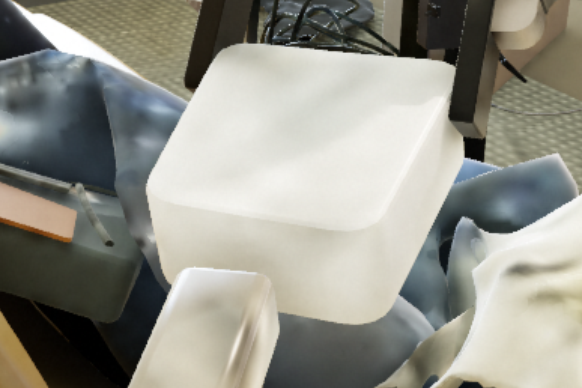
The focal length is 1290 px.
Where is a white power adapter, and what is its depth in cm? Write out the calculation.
Location: (361, 143)
Opposite edges: (149, 201), (383, 316)
Apparent span = sqrt((383 - 149)^2 + (316 - 201)^2) = 261 px
Actual span ≈ 6.5 cm
Distance = focal length * actual span / apparent span = 1290 * 6.5 / 261 = 32.1 cm
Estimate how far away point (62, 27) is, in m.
1.559
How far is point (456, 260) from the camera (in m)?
0.601
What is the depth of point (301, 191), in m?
0.319
